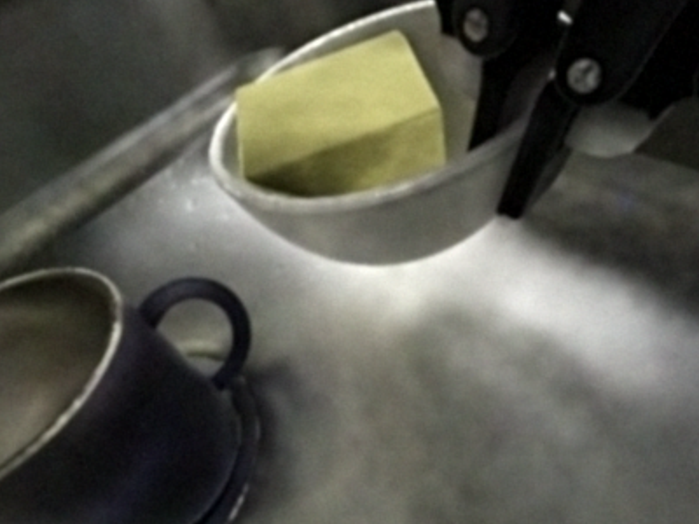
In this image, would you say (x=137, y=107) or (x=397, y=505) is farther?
(x=137, y=107)

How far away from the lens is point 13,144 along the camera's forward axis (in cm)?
31.0

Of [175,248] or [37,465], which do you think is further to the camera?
[175,248]

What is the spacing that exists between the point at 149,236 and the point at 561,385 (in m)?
0.301

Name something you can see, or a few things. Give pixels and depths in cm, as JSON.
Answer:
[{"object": "dark blue mug", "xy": [93, 427], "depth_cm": 11.0}]

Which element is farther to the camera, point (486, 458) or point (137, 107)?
point (137, 107)

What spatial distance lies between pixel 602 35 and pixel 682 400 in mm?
152

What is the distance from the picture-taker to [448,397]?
159mm

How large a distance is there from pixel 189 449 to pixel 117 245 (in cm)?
21.5

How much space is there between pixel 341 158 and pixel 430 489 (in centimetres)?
13.2

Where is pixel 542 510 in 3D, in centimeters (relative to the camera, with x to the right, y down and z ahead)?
(7.3, 9.4, 12.3)

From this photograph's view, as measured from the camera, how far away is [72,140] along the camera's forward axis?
1.088 feet

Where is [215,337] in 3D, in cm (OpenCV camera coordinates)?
(-8.0, 4.9, 22.2)

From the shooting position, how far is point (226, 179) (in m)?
0.109

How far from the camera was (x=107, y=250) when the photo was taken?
0.304m

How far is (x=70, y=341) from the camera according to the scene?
0.174 metres

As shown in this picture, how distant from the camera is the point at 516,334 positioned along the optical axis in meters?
0.167

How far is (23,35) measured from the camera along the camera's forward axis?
0.291 m
